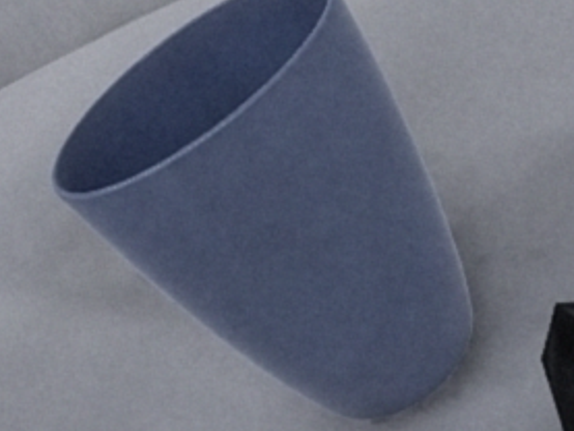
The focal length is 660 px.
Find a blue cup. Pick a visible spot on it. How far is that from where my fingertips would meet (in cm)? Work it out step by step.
Where the fingertips would meet: at (231, 351), depth ≈ 8.1 cm
Blue cup: at (307, 210), depth ≈ 12.4 cm
Ahead = object depth − fingertip depth = 12.4 − 8.1 = 4.3 cm
Right of the fingertips ≈ 1.4 cm
Down from the fingertips ≈ -1.5 cm
Distance = √(ahead² + right² + down²) = √(4.3² + 1.4² + (-1.5)²) = 4.8 cm
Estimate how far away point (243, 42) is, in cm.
18.1
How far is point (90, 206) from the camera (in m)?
0.13
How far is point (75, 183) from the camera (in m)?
0.16
